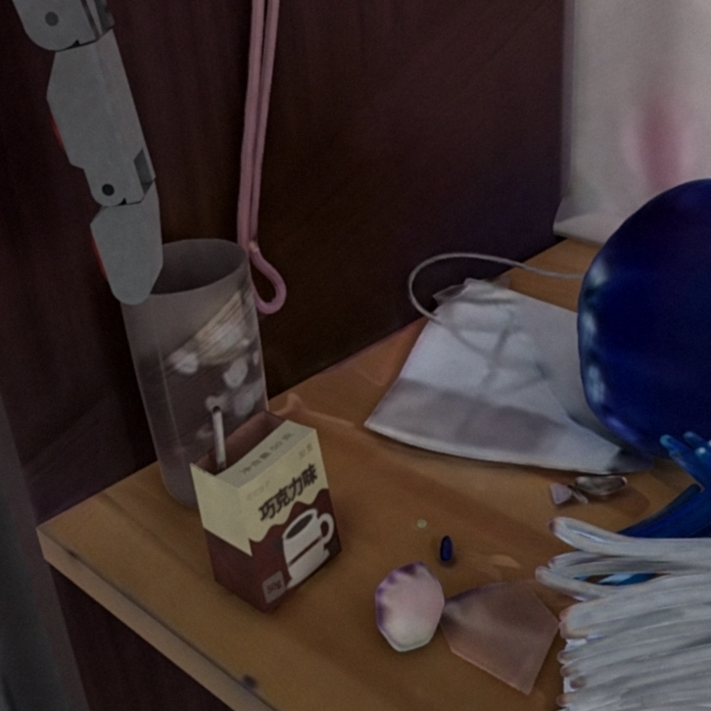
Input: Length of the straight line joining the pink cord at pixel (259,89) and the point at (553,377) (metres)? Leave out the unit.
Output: 0.284
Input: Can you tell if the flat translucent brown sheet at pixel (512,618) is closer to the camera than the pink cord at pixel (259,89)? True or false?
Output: true
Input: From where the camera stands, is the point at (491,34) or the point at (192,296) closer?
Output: point at (192,296)
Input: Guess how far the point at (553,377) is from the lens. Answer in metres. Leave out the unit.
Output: 0.743
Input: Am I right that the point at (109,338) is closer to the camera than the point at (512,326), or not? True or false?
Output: true
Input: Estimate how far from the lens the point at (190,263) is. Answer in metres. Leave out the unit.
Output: 0.655
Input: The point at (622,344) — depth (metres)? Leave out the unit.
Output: 0.616
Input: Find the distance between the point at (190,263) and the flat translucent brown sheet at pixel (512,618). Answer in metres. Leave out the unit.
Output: 0.290
